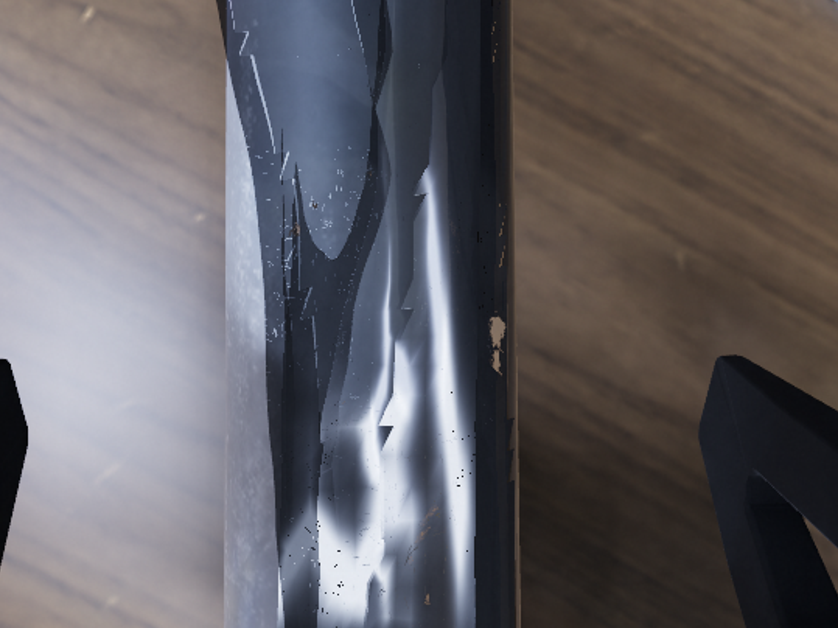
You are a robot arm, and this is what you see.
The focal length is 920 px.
In gripper-forward terms, how far away is the spot at (715, 59) from the tips? Tell me briefly.

11.0 cm or so.

Is the gripper more to the left than the spot at (715, 59) is? Answer yes or no.

yes

In this wrist-cam shot, is the spot at (554, 370) on the left or the right side of the fingers? Tell me briefly.

Right!

